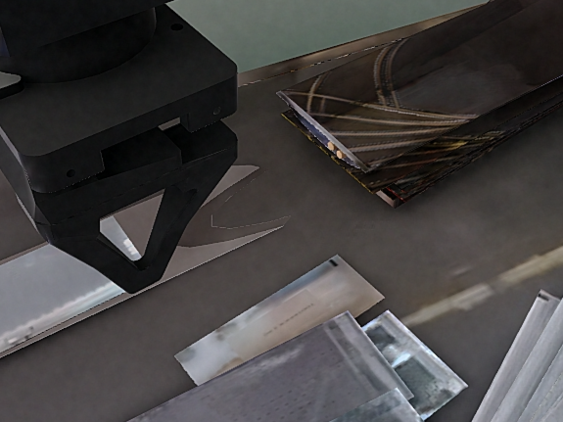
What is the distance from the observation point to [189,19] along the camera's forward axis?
1.717 metres

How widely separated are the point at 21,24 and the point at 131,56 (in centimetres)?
4.2

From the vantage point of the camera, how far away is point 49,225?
18.3cm

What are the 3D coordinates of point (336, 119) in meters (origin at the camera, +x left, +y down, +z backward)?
(-0.029, -0.048, -0.353)

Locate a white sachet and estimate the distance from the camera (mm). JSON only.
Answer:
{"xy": [546, 383], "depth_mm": 268}

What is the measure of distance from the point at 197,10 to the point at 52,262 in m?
1.537

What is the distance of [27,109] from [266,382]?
0.497 feet

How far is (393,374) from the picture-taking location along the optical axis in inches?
10.88

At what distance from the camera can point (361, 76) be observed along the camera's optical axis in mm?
380

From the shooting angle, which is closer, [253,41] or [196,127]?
[196,127]

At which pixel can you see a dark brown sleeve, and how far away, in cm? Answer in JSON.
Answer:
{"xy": [471, 48], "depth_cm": 39.8}

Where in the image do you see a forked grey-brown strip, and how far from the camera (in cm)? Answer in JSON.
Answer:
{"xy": [206, 243], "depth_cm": 33.4}

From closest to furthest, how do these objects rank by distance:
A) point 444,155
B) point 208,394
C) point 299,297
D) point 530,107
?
point 208,394 → point 299,297 → point 444,155 → point 530,107

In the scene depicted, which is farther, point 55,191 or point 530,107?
point 530,107

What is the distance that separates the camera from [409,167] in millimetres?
345

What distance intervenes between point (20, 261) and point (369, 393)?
0.176 metres

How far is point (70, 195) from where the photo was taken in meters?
0.181

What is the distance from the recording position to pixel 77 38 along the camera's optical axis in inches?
6.90

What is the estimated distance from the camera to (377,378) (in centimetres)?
27.5

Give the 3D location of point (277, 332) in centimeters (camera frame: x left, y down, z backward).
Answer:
(0.2, 5.4, -29.5)
